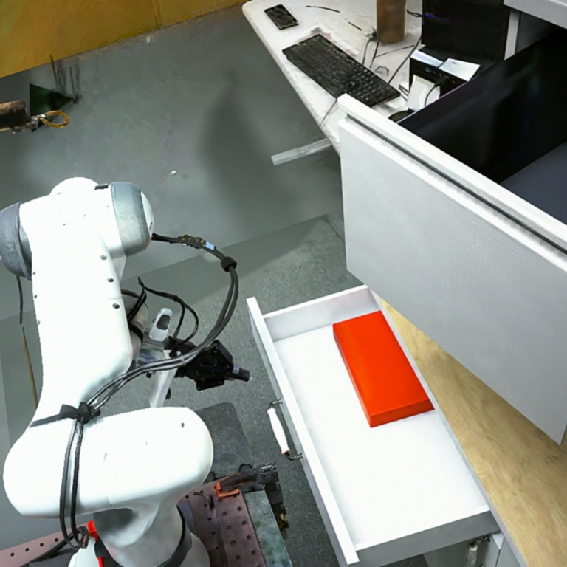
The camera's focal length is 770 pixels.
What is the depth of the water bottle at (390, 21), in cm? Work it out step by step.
Real span ~ 9.0 cm
Edge pixels: (376, 21), (405, 21)
Apparent span = 405 - 376 = 29 px
Depth = focal length * real span / apparent span = 770 * 9.0 / 29 = 239.0 cm
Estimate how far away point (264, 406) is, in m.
2.46
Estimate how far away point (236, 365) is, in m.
1.53
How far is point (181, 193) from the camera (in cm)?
325.4
